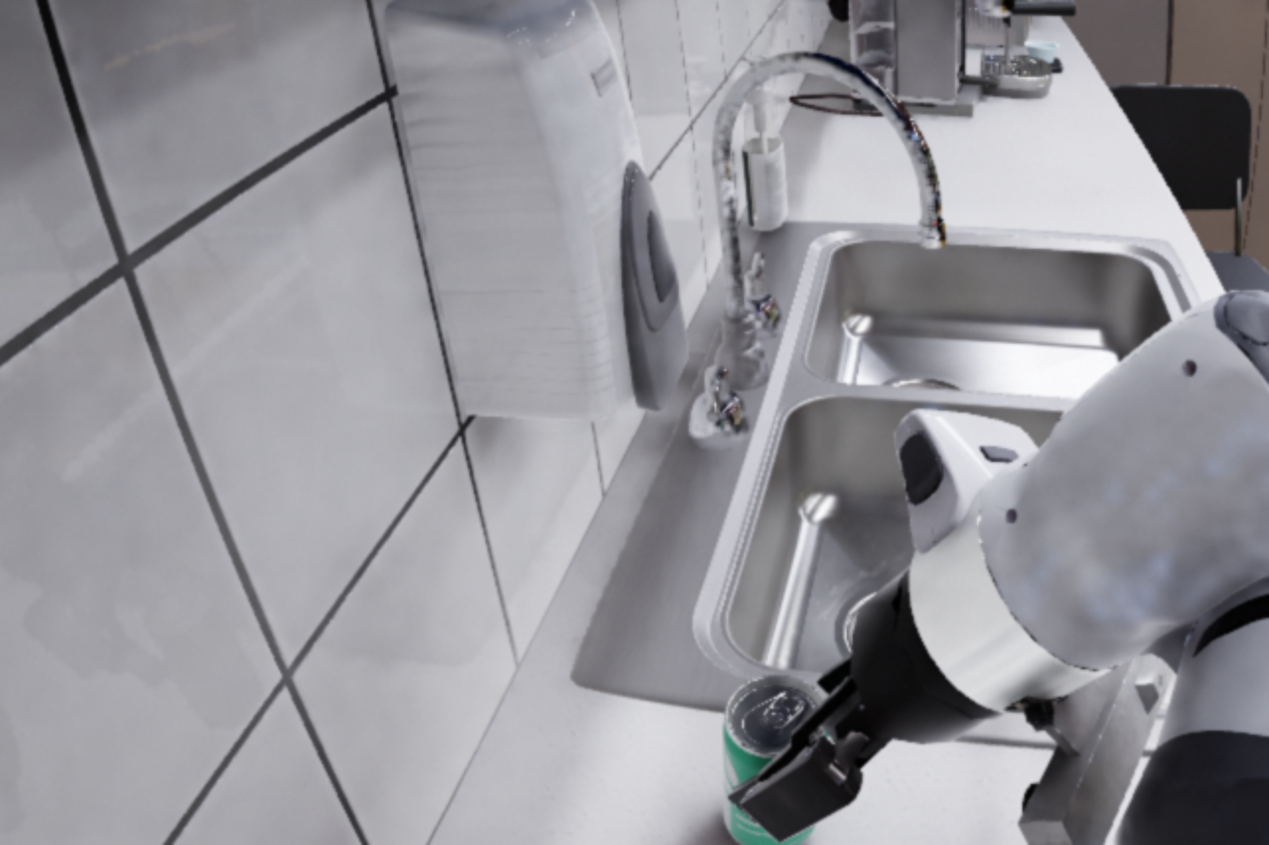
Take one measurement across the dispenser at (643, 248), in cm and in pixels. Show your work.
Actual size: about 14.2 cm
Endpoints: (632, 160), (665, 404)
Size in the image = sqrt((665 - 632)^2 + (404 - 160)^2) = 246 px
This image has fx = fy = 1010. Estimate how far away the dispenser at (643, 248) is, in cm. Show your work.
Depth = focal length * actual size / size in the image = 1010 * 14.2 / 246 = 58.3 cm
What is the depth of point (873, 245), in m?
1.22
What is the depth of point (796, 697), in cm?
50.2
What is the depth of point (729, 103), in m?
0.80
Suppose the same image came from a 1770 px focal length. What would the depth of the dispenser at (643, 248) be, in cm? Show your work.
Depth = focal length * actual size / size in the image = 1770 * 14.2 / 246 = 102.2 cm
